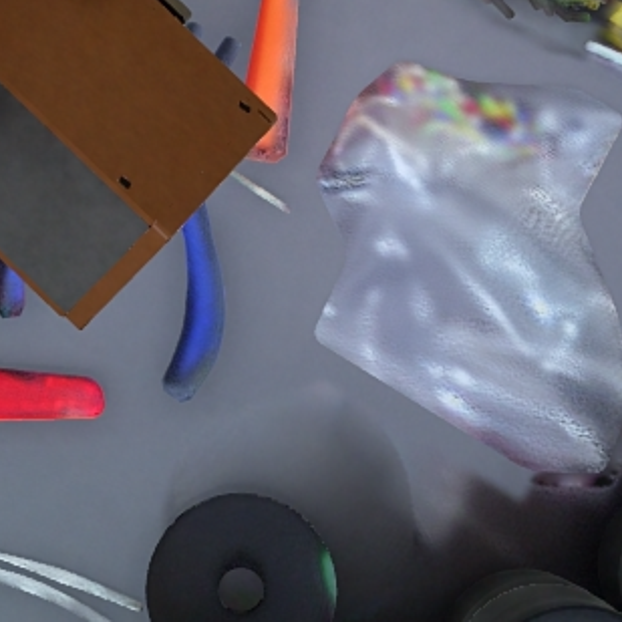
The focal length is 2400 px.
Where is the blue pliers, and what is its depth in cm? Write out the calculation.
Pixel: (202, 339)
Edge pixels: (186, 400), (210, 225)
Size in pixels = √((210 - 186)² + (400 - 225)²) = 177 px
Physical size ≈ 6.1 cm
Depth = focal length · physical size / size in pixels = 2400 · 6.1 / 177 = 82.7 cm
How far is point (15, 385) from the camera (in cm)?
82.7
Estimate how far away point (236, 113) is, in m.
0.69
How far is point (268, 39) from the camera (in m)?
0.83
